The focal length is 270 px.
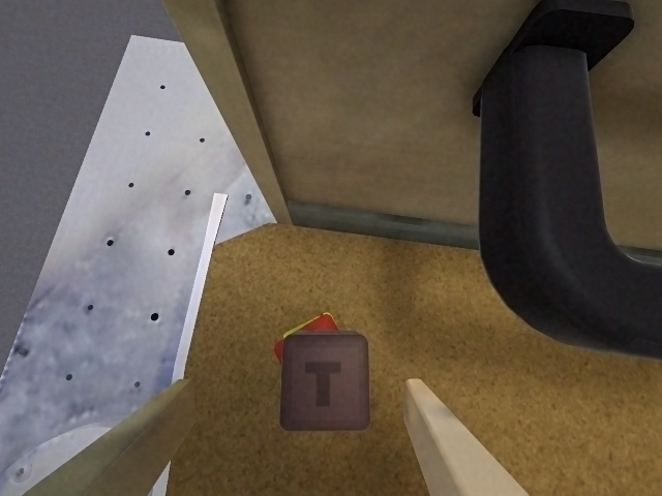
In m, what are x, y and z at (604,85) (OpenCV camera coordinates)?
(0.091, -0.054, 0.090)

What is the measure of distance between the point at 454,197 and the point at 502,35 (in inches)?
4.25

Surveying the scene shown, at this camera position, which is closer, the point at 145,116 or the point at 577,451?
the point at 577,451

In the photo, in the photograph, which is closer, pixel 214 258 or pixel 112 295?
pixel 214 258

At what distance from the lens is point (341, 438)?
189 mm

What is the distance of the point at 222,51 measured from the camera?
0.294 feet

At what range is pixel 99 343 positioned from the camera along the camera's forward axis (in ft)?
1.282

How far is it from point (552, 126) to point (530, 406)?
211mm

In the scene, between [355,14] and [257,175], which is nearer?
[355,14]

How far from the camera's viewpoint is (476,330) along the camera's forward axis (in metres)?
0.207

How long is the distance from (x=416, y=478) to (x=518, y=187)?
0.681ft

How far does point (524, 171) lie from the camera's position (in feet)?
0.222

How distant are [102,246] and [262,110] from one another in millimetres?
447

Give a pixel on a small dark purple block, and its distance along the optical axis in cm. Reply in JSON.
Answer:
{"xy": [307, 373], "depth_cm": 10.2}

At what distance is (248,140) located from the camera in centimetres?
13.6

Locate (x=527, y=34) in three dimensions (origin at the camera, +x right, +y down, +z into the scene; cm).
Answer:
(5.3, -5.8, 7.4)

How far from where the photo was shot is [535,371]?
0.201 m

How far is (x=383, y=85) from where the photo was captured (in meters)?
0.102
